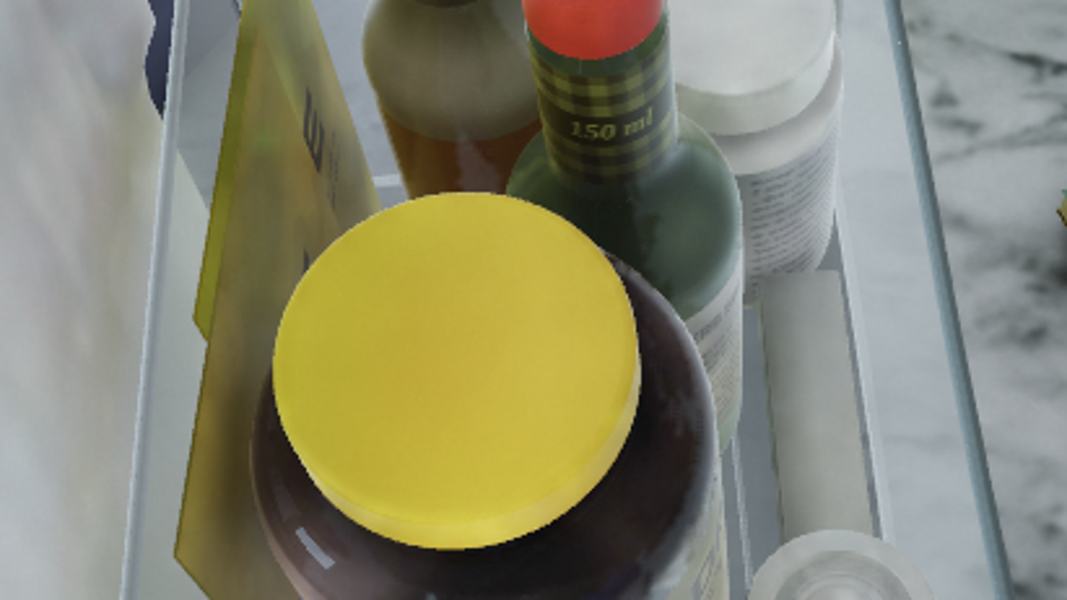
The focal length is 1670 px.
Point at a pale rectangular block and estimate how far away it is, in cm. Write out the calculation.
Location: (821, 359)
Edge pixels: (765, 410), (856, 401)
Size in the image = √((856 − 765)² + (410 − 401)²) = 91 px
Physical size ≈ 2.2 cm
Distance = focal length × physical size / size in the image = 1670 × 2.2 / 91 = 40.4 cm
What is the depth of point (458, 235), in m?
0.267
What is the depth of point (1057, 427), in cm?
42.0
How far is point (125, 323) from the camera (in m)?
0.303
